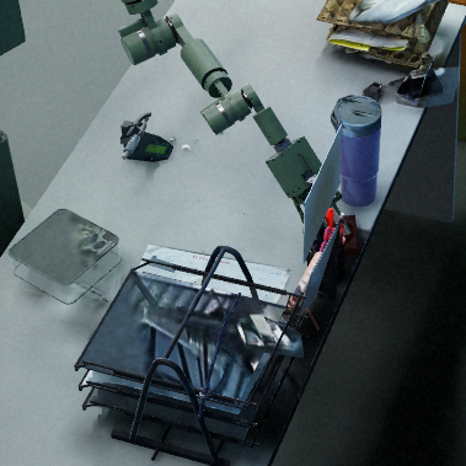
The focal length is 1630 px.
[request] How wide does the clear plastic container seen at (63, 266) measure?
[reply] About 0.6 ft.
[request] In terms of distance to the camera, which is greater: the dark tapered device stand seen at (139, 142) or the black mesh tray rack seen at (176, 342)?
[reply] The dark tapered device stand.
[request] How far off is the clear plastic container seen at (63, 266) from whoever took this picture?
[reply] About 10.9 ft.
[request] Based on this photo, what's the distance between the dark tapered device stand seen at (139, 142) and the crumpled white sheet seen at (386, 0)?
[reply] About 2.2 ft.
